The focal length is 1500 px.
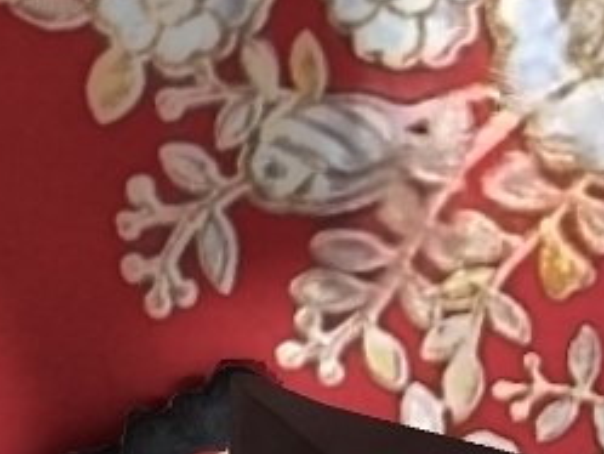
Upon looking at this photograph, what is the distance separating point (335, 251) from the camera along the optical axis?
0.879ft

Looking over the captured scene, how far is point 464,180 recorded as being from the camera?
0.265 meters

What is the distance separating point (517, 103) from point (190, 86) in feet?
0.182

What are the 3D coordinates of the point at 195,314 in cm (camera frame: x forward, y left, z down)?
(27.0, 1.9, 1.6)

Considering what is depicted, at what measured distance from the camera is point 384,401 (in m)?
0.281

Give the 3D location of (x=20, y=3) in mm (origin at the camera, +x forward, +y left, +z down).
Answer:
(245, 47, -37)

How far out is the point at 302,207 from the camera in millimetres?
264

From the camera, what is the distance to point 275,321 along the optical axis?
272 mm

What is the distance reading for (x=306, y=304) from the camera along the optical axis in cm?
27.2

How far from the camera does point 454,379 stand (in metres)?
0.280

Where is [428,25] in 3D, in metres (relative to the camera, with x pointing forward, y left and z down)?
(0.253, -0.021, -0.034)

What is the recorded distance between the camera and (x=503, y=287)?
274 millimetres

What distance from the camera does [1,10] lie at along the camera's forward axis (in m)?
0.245
